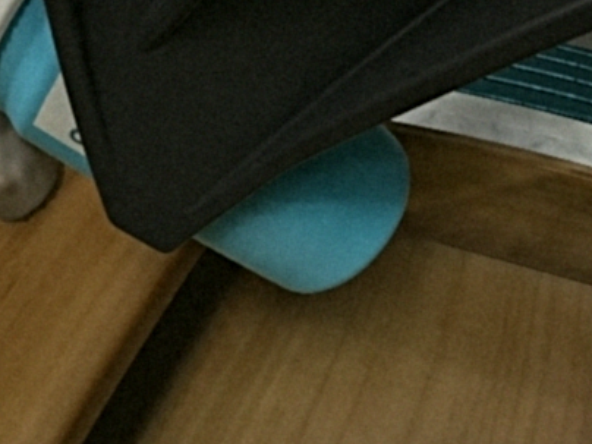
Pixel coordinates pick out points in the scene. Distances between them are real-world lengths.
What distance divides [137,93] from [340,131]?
0.02 m

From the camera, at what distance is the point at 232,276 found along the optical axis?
0.831 ft

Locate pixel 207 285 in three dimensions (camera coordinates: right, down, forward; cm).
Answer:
(-5.3, 3.8, 25.3)

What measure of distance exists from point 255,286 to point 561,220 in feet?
0.56

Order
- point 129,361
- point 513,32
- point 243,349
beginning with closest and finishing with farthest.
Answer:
point 513,32 → point 129,361 → point 243,349

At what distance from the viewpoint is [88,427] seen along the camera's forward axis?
11.6cm

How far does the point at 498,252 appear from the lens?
8.72 inches

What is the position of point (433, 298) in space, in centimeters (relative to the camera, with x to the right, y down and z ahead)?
(7.4, 4.1, 22.1)

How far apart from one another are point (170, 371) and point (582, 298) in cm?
23.3

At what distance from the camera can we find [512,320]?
0.20 metres

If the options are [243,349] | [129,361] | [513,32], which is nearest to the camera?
[513,32]

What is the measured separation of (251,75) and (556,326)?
8.57 inches

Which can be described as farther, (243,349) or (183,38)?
(243,349)

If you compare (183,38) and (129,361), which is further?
(129,361)

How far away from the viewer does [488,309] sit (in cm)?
20.9

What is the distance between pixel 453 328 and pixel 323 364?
2.75 inches

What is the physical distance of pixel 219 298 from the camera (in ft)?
0.81

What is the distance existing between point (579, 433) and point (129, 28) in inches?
9.04

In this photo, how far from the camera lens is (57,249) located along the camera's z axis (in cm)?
15.6

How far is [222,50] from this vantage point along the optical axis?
0.146 ft

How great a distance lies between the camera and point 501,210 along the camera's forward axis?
0.20m

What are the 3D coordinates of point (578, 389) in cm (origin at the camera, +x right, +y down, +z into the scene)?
(14.2, 8.3, 17.1)

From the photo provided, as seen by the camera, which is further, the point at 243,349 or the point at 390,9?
the point at 243,349
